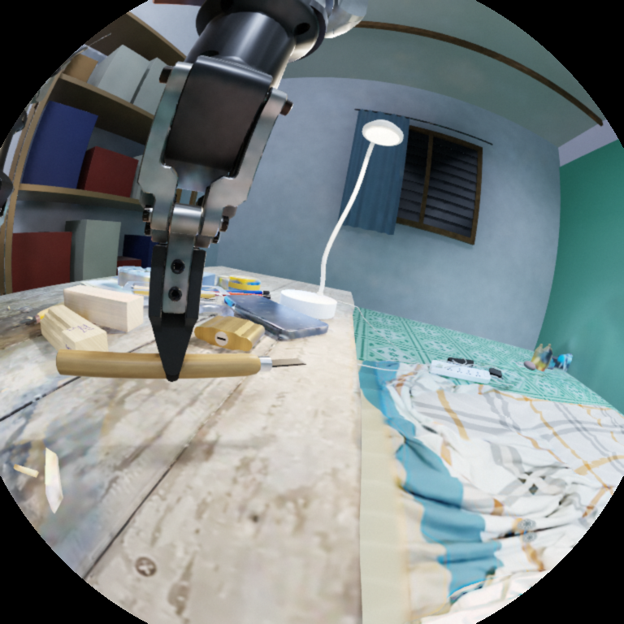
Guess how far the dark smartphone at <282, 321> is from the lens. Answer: roughly 30.5 centimeters
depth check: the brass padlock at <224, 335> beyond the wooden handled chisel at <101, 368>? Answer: yes
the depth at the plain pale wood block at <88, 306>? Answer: roughly 18.2 centimeters
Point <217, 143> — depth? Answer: roughly 5.8 centimeters
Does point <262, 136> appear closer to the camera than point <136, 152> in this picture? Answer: yes
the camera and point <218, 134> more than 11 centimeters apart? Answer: no
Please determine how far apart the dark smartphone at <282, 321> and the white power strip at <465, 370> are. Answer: roughly 106.1 centimeters
